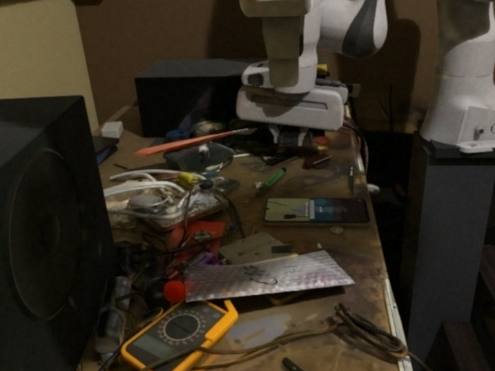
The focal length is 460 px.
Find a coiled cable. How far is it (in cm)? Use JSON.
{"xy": [371, 330], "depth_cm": 47.8}
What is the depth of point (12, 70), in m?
0.952
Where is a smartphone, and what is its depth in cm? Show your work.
Position in the image: (331, 208)
Endpoints: (264, 210), (368, 210)
Size in pixels = 368 - 264 = 104 px
Real size ≈ 16.3 cm
Distance = focal length * real size / size in pixels = 460 * 16.3 / 104 = 72.1 cm
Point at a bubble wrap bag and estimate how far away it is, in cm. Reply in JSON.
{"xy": [206, 283], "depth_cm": 51.7}
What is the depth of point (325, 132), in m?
1.062
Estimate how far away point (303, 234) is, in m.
0.677
